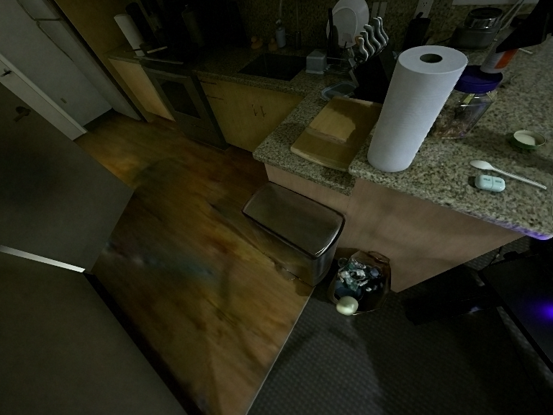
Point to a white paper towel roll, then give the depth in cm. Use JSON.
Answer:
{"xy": [412, 106], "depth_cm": 44.2}

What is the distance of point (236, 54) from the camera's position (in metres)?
1.649

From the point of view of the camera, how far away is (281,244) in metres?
0.964

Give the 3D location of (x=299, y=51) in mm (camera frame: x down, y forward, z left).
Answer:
(-1208, 1492, -181)

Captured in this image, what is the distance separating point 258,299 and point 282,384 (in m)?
0.475

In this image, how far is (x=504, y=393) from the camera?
3.165 feet

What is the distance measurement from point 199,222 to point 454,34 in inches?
80.69

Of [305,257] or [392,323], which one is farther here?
[392,323]

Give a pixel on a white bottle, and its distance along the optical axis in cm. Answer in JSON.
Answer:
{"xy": [495, 61], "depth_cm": 49.1}

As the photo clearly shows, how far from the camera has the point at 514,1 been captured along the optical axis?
0.907 m

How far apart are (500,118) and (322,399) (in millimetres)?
1500

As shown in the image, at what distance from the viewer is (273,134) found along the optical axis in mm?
982

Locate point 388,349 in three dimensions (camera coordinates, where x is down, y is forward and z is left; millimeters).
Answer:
(826, 1119, -651)

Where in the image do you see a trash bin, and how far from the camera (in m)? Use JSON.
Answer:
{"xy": [276, 217], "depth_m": 0.945}

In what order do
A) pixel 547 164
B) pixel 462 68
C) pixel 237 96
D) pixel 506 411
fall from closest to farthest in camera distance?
1. pixel 462 68
2. pixel 547 164
3. pixel 506 411
4. pixel 237 96

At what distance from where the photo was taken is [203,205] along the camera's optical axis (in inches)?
75.01

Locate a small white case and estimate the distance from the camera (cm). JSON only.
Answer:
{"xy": [484, 181], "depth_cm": 52.3}

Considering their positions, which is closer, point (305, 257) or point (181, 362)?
point (305, 257)

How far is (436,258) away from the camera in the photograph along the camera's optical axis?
78.3cm

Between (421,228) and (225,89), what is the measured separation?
1.667m

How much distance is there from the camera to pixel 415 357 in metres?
1.085
